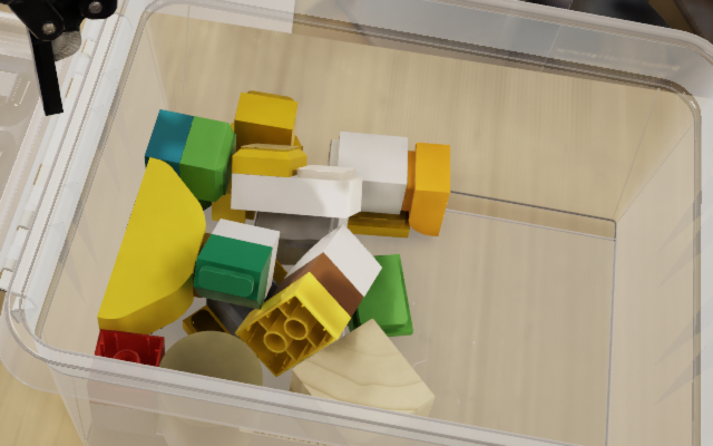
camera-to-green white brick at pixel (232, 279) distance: 57.7cm
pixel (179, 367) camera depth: 58.6cm
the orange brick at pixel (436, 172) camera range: 66.7cm
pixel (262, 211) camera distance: 64.0cm
